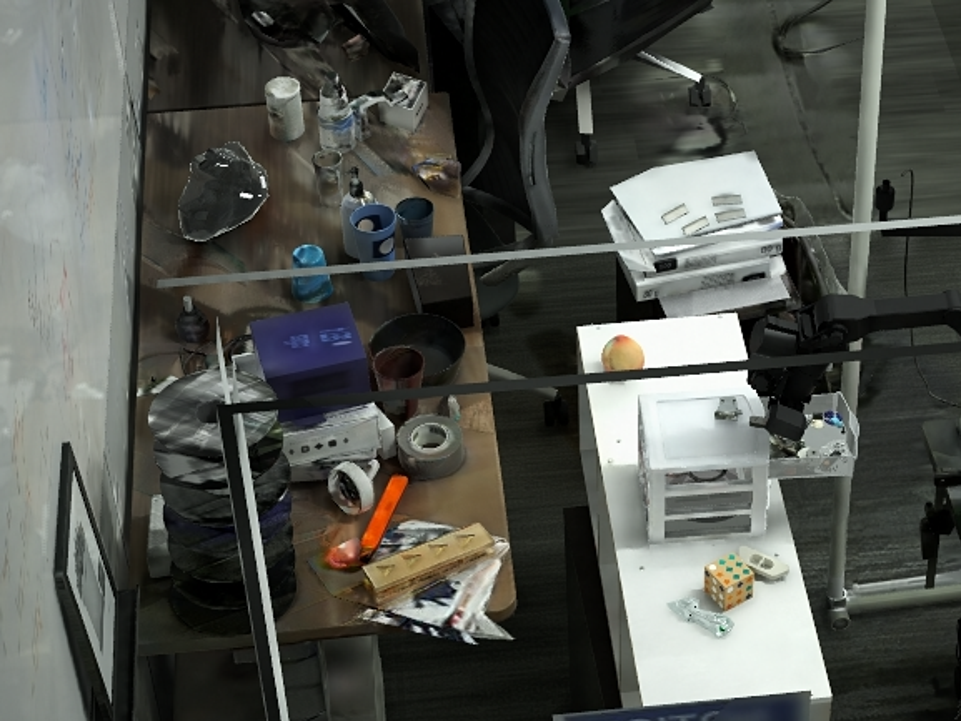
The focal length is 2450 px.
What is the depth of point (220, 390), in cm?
382.3
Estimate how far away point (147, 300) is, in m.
4.605
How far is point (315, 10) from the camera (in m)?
5.249
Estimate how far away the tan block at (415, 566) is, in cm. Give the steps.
Actual size: about 22.5 cm
Endpoints: (365, 587), (491, 537)
Apparent size = sqrt((491 - 365)^2 + (587 - 537)^2) = 136 px
Depth = focal length * actual size / apparent size = 2450 * 22.5 / 136 = 405.3 cm
